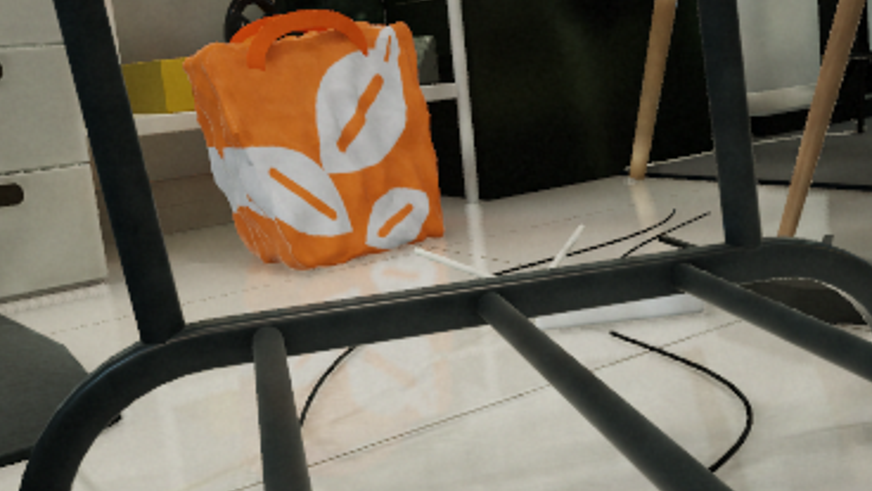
<question>Would you mind estimating how wide the orange shopping bag at [321, 110] is?</question>
<answer>roughly 33.2 cm</answer>
<question>Identify the one closer to the camera: the orange shopping bag at [321, 110] or the clothes rack at [707, 281].</question>
<answer>the clothes rack</answer>
